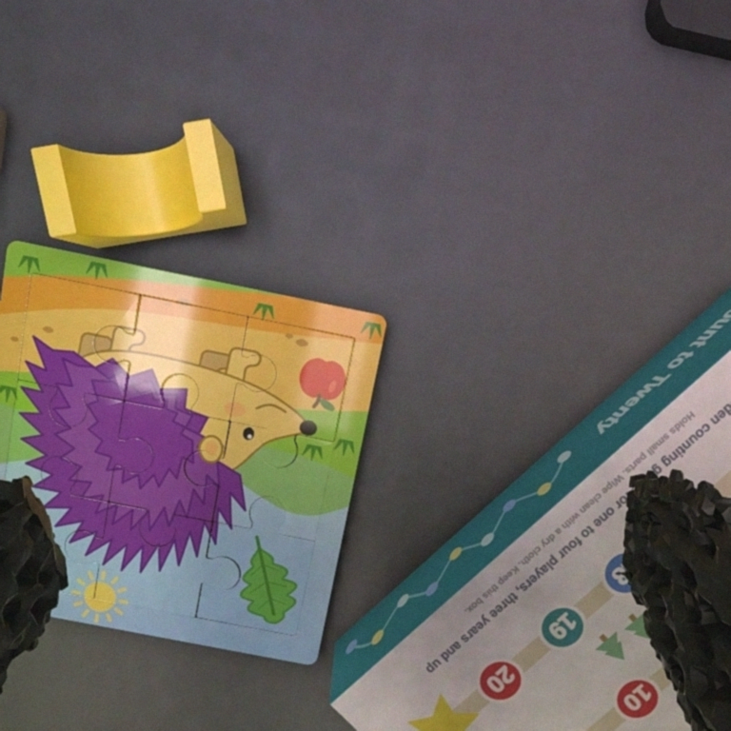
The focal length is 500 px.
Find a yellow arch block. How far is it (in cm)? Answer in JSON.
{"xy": [211, 196], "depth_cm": 16.0}
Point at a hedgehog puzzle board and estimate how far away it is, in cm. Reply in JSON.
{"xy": [30, 258], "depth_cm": 18.5}
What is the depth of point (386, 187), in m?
0.188
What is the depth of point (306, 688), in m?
0.210
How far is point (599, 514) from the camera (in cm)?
16.7
